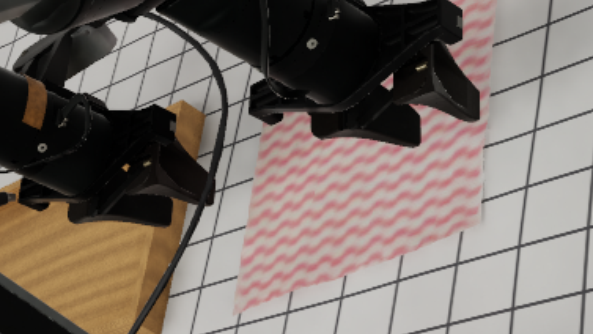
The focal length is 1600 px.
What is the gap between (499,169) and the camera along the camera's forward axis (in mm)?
950

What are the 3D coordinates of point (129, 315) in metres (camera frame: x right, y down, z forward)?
(-0.116, 0.103, 1.115)

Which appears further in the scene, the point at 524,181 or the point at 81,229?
the point at 81,229

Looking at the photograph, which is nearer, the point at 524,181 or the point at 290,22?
the point at 290,22

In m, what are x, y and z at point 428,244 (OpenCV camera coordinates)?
(0.079, 0.047, 0.959)

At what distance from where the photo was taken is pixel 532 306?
2.870 ft

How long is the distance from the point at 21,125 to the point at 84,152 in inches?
1.88

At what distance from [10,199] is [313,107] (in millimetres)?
313

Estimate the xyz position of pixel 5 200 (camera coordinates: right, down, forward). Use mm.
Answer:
(-202, 23, 1111)

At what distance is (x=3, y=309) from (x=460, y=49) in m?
0.503

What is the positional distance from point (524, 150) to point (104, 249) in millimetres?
400

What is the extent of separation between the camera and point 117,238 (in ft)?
3.979

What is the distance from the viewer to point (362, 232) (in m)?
1.011

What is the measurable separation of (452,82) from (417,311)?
13.7cm

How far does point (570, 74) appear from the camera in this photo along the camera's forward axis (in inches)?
37.21

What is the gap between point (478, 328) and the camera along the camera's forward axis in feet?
2.941

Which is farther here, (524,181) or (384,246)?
(384,246)

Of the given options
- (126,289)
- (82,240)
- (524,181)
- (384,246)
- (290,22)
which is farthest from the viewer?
(82,240)

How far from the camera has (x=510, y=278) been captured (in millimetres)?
898

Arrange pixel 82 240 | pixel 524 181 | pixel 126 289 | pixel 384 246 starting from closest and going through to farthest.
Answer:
pixel 524 181 → pixel 384 246 → pixel 126 289 → pixel 82 240

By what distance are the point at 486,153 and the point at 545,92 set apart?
5.1 cm

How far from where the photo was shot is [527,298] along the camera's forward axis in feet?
2.888

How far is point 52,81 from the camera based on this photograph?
102.7 centimetres
